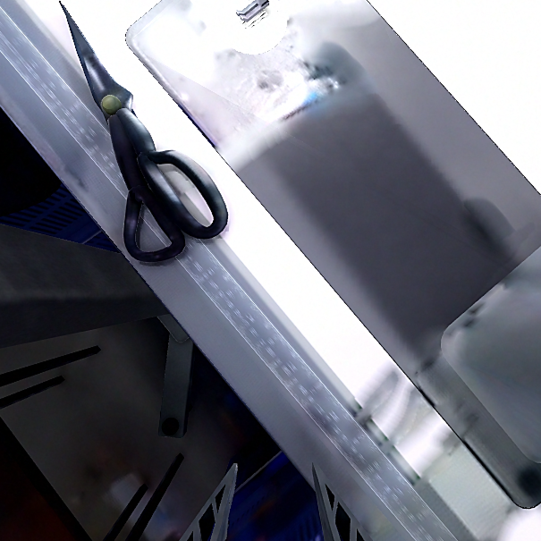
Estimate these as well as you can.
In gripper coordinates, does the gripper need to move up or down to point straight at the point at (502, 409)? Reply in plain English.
In the tool frame, pointing straight at the point at (502, 409) requires the gripper to move down.
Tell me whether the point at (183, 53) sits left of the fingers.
yes
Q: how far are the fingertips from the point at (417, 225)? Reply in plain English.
Right now, the point at (417, 225) is 19.4 cm from the gripper tips.
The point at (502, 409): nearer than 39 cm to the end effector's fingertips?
yes
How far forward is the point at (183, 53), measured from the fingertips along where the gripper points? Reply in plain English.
Counting only the direction the gripper points, the point at (183, 53) is ahead of the jaw tips by 16.5 cm.
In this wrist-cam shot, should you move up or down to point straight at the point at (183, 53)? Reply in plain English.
The gripper, to aim squarely at the point at (183, 53), must move in the image up.
